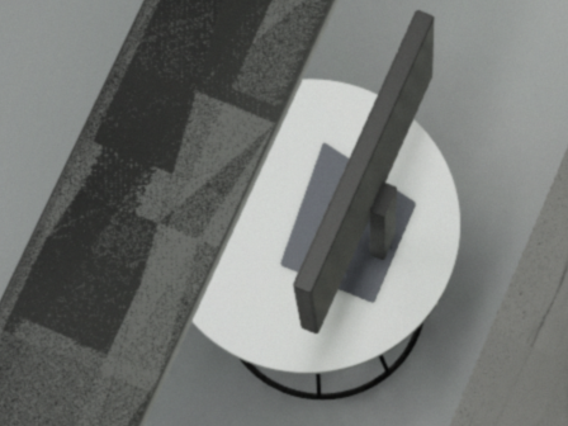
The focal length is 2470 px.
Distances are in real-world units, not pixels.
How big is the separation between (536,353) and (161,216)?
6.824 ft

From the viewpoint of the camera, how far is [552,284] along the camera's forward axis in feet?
15.212

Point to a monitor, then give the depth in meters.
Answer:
(331, 233), 4.193 meters

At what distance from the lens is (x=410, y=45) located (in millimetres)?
4277

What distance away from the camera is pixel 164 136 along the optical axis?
2652 mm

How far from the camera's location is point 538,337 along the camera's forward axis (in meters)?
4.610

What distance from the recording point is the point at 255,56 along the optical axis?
2701mm

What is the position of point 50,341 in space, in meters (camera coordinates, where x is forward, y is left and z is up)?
(2.598, 0.245, -0.135)

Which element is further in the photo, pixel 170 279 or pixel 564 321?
pixel 564 321

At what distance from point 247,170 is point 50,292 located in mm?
246

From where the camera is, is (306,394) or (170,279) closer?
(170,279)

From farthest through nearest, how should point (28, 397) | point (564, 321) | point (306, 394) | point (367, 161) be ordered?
point (306, 394) > point (564, 321) > point (367, 161) > point (28, 397)

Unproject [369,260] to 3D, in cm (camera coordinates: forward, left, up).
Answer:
(480.7, -16.6, -9.2)

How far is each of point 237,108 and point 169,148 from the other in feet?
0.306

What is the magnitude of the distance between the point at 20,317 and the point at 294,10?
44.9 cm

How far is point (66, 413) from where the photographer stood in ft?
8.546

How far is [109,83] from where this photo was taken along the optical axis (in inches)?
105.16

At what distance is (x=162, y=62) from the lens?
2.674 m
